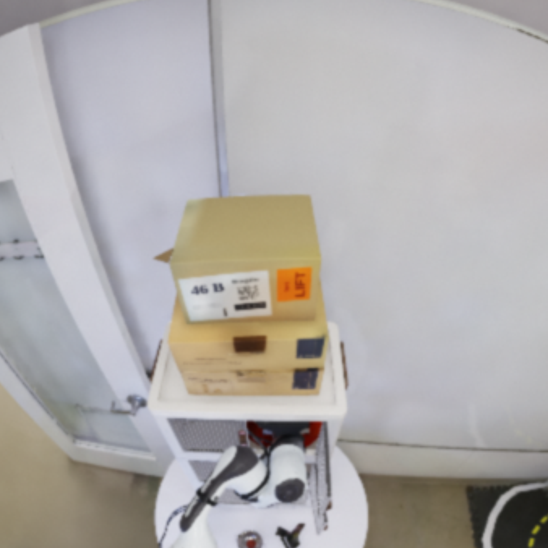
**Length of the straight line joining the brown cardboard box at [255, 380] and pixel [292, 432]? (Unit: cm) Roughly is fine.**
21

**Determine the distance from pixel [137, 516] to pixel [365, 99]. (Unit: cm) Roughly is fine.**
239

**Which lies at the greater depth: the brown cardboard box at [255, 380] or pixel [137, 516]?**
pixel [137, 516]

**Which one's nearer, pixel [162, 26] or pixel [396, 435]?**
pixel [162, 26]

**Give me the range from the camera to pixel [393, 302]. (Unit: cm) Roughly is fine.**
113

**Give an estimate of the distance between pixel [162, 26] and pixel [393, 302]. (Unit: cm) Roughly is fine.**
99

